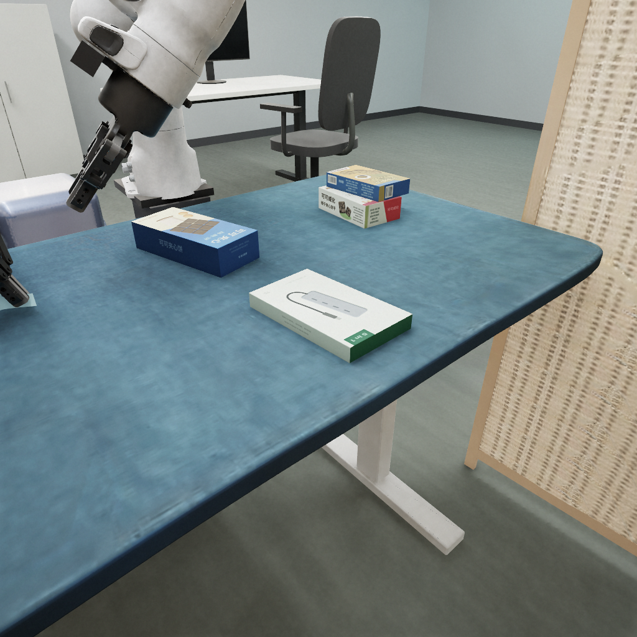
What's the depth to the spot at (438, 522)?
The spot at (438, 522) appears at a camera distance of 121.4 cm.
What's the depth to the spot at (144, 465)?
The spot at (144, 465) appears at a camera distance of 44.4 cm.
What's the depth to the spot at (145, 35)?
The spot at (145, 35) appears at a camera distance of 54.2 cm.
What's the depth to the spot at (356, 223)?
The spot at (356, 223) appears at a camera distance of 96.9 cm.
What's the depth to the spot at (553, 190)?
The spot at (553, 190) appears at a camera distance of 95.3 cm.
